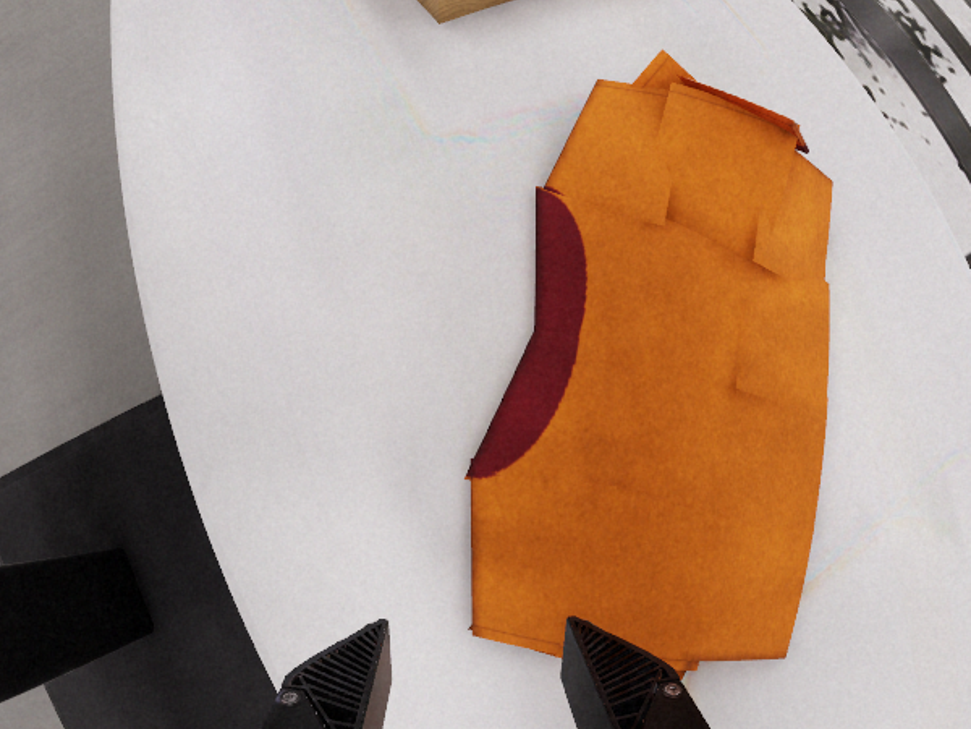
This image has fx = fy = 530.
1. Which way is the shirt @ column 589, row 504 from the fingertips, left or right, and how far?
5.8cm right.
2. Estimate the gripper-frame move that brings the fingertips to the spot at column 620, row 269.
8.2cm right; 13.9cm up; 11.6cm forward.
3. Measured only along the gripper's pointing direction, how far away from the fingertips is the spot at column 667, row 507?
7.8cm.
4. the spot at column 376, row 213 relative to the jaws, all three axes please
5.2cm left; 17.4cm up; 13.9cm forward.
